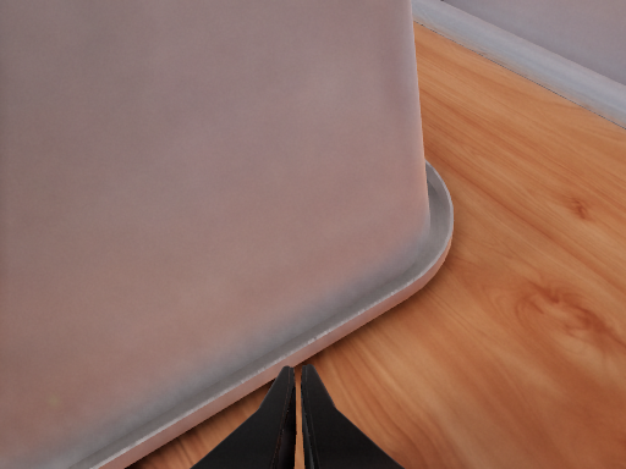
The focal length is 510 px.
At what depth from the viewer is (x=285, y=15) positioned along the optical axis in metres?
0.14

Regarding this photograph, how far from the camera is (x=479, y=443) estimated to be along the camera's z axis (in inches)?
7.20

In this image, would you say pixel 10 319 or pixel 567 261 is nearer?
pixel 10 319

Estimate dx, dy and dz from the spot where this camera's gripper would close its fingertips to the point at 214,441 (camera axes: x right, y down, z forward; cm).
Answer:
(-3.1, 3.8, 4.4)

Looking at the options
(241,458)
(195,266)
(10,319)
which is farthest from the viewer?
(195,266)

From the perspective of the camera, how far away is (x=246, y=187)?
0.16 metres

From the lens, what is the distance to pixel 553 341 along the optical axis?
0.694 feet

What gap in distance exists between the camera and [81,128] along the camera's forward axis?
0.415 ft

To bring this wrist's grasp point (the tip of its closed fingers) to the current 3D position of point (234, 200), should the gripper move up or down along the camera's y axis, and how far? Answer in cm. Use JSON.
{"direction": "up", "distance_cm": 4.8}

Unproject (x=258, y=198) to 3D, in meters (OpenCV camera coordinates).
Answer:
(-0.018, -0.012, 0.166)

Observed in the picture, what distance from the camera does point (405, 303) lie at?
0.23m

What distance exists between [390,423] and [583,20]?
31.3 cm

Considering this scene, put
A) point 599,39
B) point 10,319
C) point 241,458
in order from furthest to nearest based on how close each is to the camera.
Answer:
point 599,39 → point 10,319 → point 241,458

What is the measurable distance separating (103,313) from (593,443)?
17.4 cm

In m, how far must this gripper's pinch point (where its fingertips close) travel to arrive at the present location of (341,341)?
0.07

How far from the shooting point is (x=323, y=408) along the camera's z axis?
0.10 m

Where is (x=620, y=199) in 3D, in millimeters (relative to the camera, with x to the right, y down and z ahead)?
(163, -18, 270)

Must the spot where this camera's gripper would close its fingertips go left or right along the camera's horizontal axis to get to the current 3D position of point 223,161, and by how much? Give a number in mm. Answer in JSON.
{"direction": "left", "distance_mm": 23}

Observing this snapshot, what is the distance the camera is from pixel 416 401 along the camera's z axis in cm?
19.4

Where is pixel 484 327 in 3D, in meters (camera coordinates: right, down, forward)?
(0.073, 0.040, 0.216)

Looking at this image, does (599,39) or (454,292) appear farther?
(599,39)

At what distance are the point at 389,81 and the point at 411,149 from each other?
0.04m

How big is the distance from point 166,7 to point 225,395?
128mm

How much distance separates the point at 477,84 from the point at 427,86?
0.04 metres

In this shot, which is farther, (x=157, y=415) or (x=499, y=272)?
(x=499, y=272)

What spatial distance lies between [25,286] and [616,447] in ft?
0.66

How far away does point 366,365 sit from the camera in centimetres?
20.5
